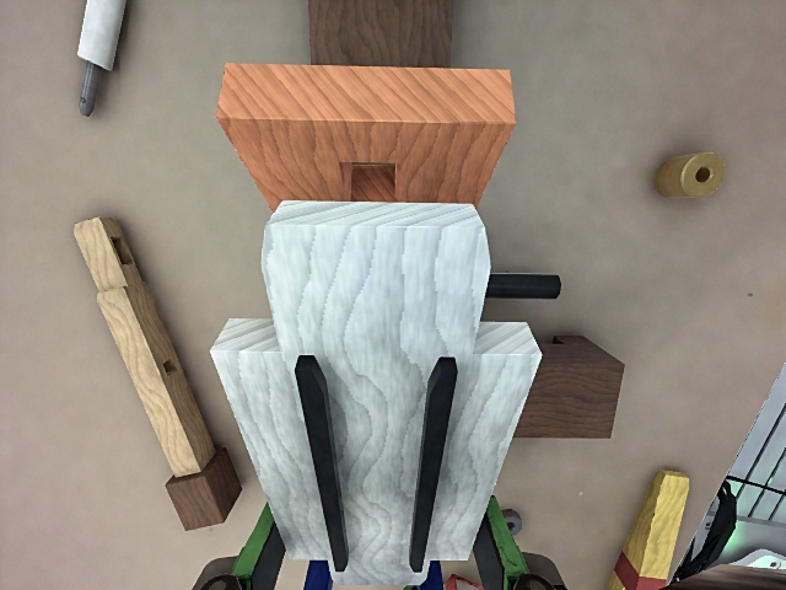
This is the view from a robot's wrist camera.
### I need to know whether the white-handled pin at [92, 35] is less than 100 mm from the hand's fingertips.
No.

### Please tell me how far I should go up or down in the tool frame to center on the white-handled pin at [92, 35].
233 mm up.

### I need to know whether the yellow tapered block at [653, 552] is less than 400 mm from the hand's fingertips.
Yes.

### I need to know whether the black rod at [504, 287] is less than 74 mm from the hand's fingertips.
No.

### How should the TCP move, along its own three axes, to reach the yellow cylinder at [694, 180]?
186 mm right, then 156 mm up, then 68 mm forward.

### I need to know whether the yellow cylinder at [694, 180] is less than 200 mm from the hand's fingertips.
No.

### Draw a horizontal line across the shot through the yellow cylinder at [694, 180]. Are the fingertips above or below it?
Below.

